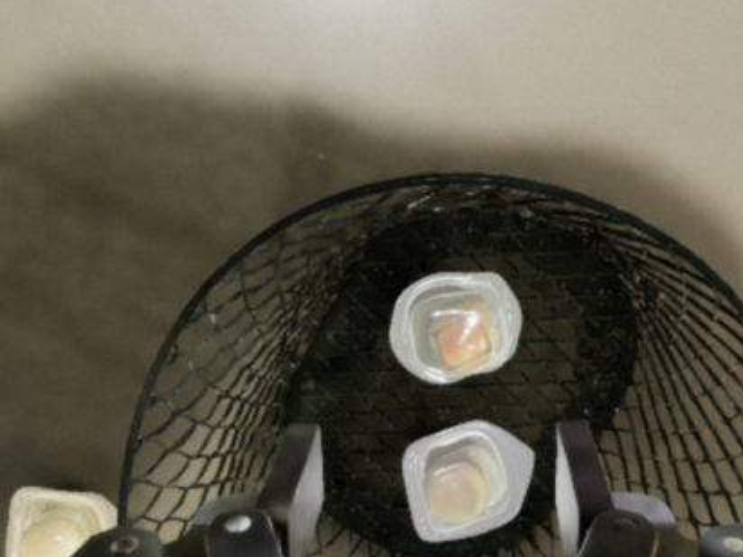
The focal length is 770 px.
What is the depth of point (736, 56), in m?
0.269
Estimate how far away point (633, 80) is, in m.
0.272
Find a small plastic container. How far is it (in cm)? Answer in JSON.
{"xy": [467, 312], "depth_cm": 25.8}
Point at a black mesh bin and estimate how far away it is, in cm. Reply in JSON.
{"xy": [334, 374], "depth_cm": 29.5}
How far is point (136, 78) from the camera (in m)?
0.273
